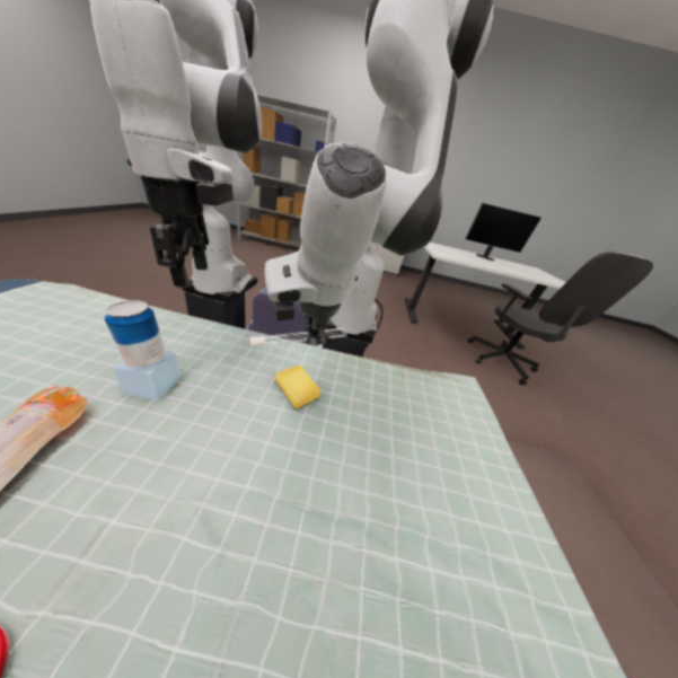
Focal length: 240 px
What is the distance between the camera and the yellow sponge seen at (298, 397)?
497 mm
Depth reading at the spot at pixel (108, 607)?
260 mm
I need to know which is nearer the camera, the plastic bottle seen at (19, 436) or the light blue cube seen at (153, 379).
the plastic bottle
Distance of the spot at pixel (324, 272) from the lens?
297 mm
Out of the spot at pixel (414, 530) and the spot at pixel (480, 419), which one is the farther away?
the spot at pixel (480, 419)
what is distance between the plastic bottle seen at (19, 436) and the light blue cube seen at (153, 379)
157 mm
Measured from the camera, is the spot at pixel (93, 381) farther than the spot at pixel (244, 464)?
yes
